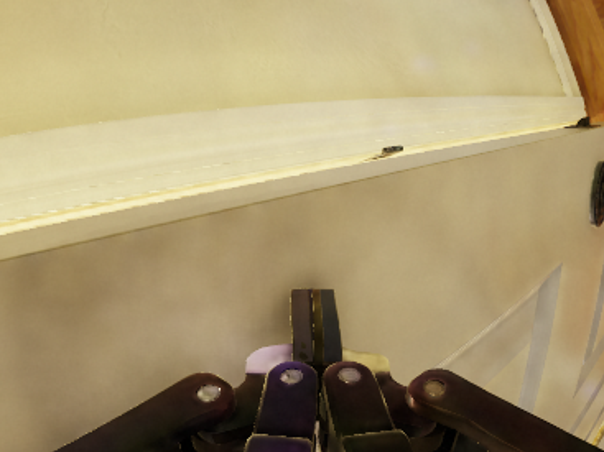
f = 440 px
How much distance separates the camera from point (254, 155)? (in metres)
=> I'd estimate 0.425 metres.
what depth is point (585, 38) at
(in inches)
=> Maybe 39.8 inches.
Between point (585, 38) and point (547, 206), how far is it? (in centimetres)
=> It's about 112.0 centimetres.
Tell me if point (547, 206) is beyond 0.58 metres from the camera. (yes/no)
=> no
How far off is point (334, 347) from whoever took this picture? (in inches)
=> About 4.3 inches.
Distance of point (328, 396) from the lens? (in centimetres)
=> Estimated at 9.0 centimetres.
